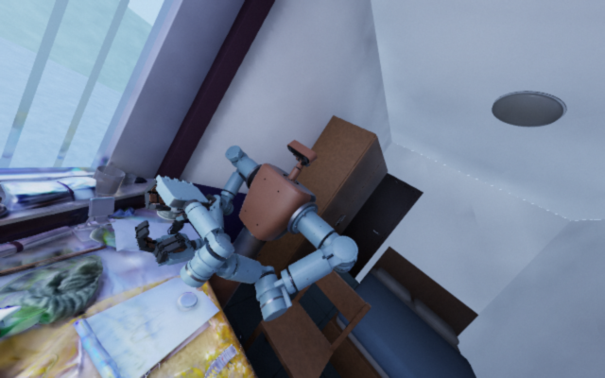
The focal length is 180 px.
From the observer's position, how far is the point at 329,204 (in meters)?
1.67

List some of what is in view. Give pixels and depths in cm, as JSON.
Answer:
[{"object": "flat rectangular sheet", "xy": [129, 324], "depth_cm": 50.0}, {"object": "folding phone stand", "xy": [105, 204], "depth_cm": 63.1}, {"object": "chair", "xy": [297, 352], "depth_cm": 105.0}, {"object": "grey translucent container", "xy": [107, 177], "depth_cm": 68.9}]

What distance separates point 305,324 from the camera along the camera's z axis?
126.6 cm

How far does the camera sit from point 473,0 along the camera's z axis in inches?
40.01

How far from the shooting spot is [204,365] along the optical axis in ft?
1.71

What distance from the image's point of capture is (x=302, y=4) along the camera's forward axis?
1.05m

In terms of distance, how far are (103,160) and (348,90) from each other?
1.87m

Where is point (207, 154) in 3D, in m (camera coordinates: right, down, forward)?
(-0.623, -0.226, 1.155)

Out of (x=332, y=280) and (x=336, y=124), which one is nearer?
(x=332, y=280)

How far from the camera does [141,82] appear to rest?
67.7 centimetres

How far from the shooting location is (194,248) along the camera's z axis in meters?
0.68

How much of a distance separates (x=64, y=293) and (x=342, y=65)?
1978 millimetres

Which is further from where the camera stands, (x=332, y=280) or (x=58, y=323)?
(x=332, y=280)

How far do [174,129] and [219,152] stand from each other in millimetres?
301

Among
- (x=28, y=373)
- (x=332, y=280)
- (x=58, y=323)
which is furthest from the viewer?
(x=332, y=280)

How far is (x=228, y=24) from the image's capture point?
0.85 m

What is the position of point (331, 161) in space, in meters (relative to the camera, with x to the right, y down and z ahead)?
(0.281, -0.272, 1.719)

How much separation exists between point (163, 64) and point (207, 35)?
25.0 centimetres
